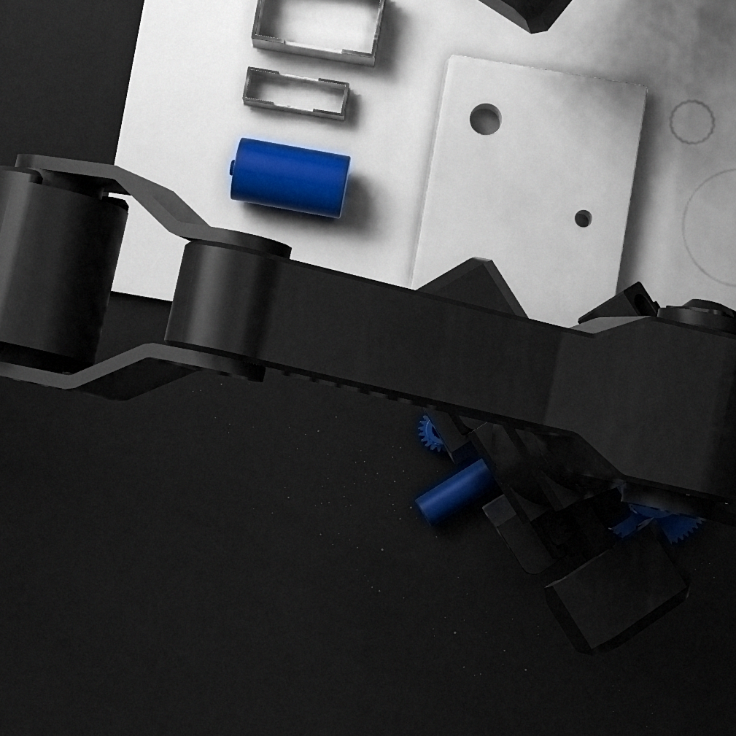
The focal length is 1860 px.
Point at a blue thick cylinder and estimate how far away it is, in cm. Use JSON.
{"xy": [281, 165], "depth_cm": 95.6}
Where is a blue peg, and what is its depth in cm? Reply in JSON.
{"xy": [443, 504], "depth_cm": 95.8}
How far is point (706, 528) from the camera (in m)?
0.969
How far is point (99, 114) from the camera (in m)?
1.002
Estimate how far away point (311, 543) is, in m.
0.974
